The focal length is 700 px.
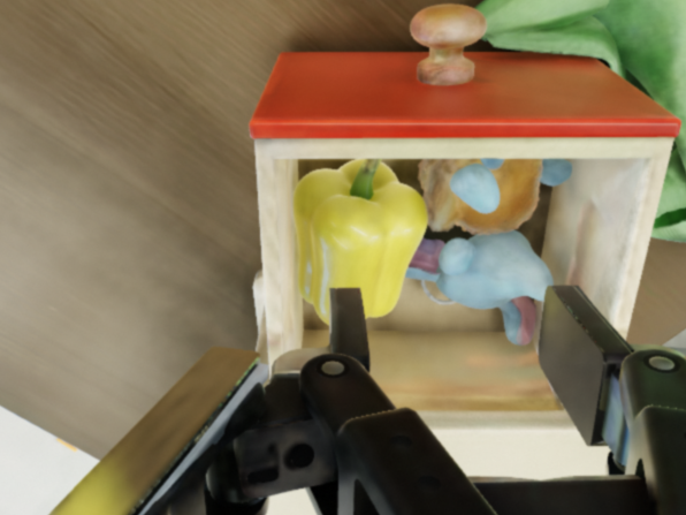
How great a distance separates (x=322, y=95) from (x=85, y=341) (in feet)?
0.680

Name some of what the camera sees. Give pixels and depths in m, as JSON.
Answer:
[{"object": "yellow bell pepper", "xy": [356, 237], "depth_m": 0.245}]

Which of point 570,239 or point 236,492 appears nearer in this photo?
point 236,492

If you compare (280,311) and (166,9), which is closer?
(280,311)

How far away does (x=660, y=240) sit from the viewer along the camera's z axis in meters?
0.313

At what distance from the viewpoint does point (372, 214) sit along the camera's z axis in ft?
0.807

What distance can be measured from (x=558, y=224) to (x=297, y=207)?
103 millimetres

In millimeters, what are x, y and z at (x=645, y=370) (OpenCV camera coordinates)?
(54, 20, 126)

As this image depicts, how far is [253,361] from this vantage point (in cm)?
12.0

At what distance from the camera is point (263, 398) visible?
11.9cm

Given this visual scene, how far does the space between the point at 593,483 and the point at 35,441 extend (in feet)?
4.846

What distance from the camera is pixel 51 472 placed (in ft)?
4.673

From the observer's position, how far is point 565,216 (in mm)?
270

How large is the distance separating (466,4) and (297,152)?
0.111 metres

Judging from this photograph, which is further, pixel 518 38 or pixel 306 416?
pixel 518 38

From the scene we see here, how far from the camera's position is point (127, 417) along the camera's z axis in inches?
14.90

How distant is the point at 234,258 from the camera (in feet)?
1.063

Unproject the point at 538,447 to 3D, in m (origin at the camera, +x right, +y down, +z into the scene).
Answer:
(0.064, 0.062, 0.229)
